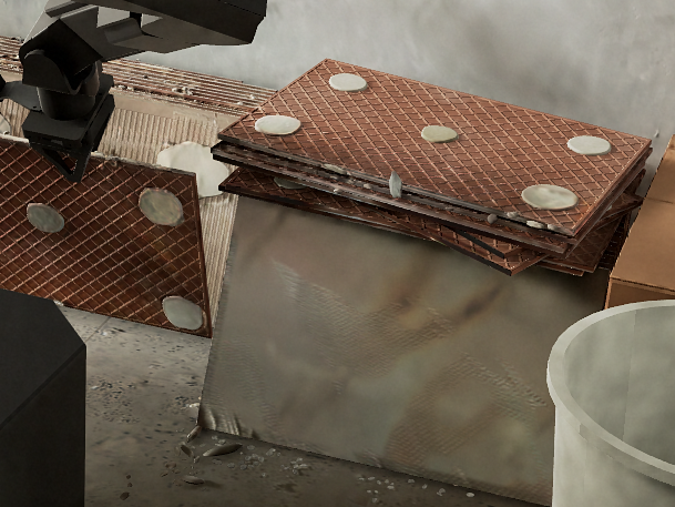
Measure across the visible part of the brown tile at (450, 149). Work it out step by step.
Actual span ≈ 39.6 cm
Edges: (262, 103), (612, 190)
Span in the image = sqrt((612 - 262)^2 + (190 - 103)^2) = 361 px
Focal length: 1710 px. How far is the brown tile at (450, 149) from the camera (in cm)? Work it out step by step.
Distance = focal length * actual span / span in the image = 1710 * 39.6 / 361 = 187.6 cm
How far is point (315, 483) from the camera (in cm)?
174.3
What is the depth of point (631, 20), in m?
1.925
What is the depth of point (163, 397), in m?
1.864
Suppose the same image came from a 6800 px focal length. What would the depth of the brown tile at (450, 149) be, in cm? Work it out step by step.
Distance = focal length * actual span / span in the image = 6800 * 39.6 / 361 = 745.9 cm
